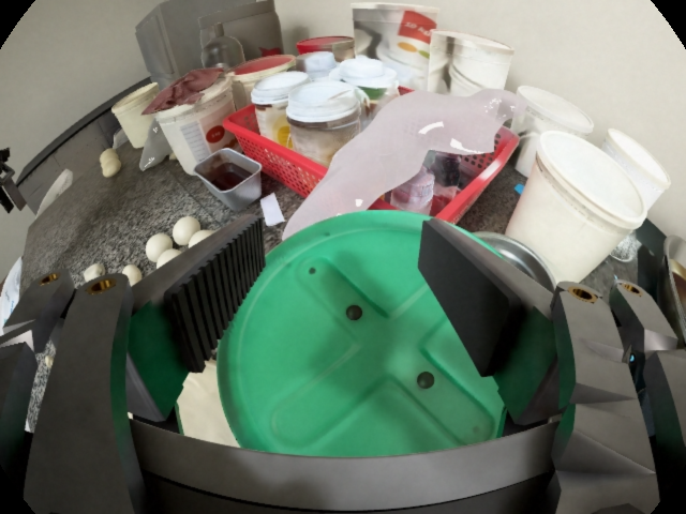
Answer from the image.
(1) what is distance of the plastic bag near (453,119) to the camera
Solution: I'd estimate 0.296 metres.
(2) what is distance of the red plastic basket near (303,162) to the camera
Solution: I'd estimate 0.343 metres.
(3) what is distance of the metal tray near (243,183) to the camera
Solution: I'd estimate 0.417 metres.
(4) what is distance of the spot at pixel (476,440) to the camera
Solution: I'd estimate 0.095 metres.
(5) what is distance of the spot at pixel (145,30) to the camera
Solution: I'd estimate 0.878 metres.
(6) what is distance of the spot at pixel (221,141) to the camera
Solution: I'd estimate 0.503 metres.
